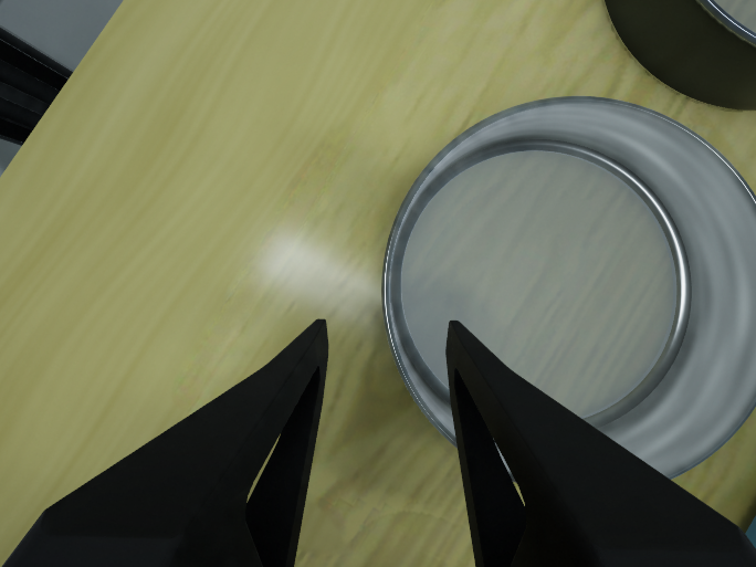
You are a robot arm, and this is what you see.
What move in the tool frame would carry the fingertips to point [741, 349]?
The TCP reaches point [741, 349] after a tool-frame translation of 13.9 centimetres to the right, 2.1 centimetres down and 1.7 centimetres forward.
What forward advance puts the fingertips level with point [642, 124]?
About 6.0 centimetres along the axis.
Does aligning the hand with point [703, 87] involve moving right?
Yes
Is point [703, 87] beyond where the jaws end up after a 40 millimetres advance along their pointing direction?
Yes
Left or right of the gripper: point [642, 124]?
That's right.
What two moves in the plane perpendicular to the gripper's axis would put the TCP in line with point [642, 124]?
Shift 10.0 centimetres to the right and 5.6 centimetres up.
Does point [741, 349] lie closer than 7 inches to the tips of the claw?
Yes
